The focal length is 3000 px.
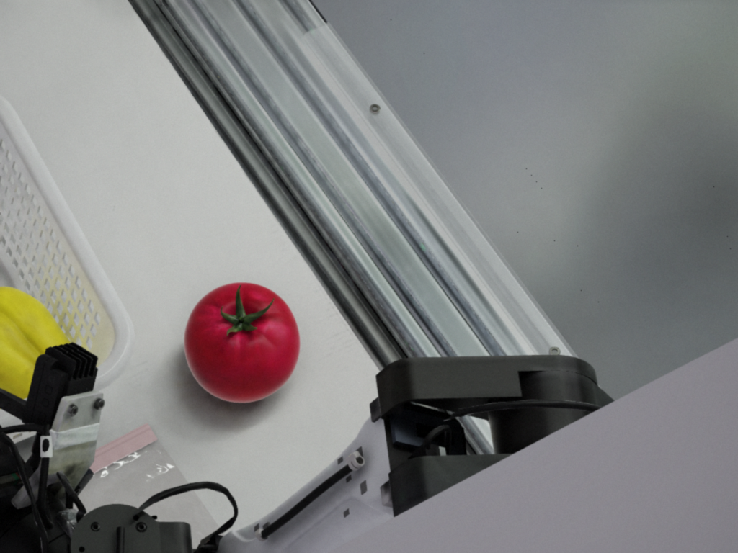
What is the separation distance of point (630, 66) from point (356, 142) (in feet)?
0.706

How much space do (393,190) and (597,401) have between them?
1.753 ft

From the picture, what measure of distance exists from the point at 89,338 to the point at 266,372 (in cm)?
14.2

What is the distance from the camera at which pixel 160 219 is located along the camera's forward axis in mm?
2139

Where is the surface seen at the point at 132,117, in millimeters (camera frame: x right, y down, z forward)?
(-172, -116, 2186)

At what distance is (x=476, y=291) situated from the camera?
2105mm

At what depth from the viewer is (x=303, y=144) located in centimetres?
216.7

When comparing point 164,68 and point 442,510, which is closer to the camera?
point 442,510

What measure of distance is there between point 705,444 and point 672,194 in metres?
1.140

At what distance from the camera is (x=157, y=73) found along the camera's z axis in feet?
7.243

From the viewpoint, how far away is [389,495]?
1598mm

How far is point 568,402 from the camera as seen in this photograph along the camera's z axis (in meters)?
1.581

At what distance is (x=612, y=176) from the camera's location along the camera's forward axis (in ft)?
7.091

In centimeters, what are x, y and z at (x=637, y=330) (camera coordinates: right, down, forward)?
(18.7, 3.7, 209.3)

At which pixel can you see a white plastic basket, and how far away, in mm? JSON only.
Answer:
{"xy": [117, 336], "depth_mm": 1962}

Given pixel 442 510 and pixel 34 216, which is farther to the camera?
pixel 34 216

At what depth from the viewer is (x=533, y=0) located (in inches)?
88.32

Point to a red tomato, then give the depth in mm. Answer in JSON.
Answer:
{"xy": [243, 325], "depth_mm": 2023}
